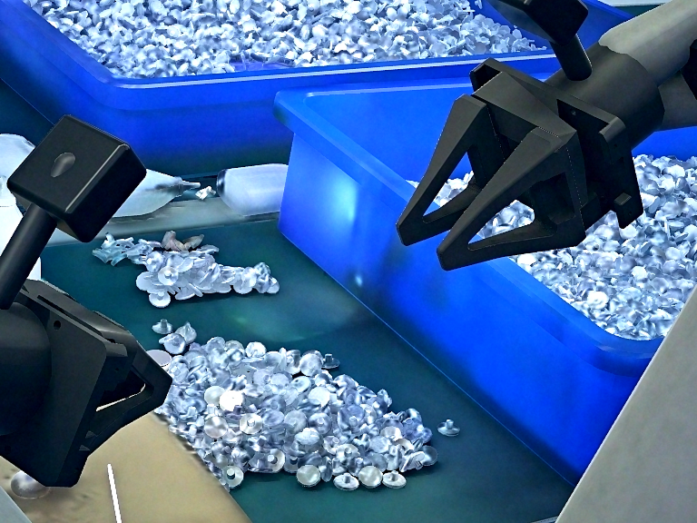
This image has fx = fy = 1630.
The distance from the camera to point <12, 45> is 139 centimetres.
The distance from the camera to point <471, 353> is 101 centimetres.
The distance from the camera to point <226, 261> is 116 centimetres.
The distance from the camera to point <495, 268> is 95 centimetres.
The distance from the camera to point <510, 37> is 169 centimetres.
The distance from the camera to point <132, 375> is 77 centimetres.
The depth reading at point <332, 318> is 110 centimetres.
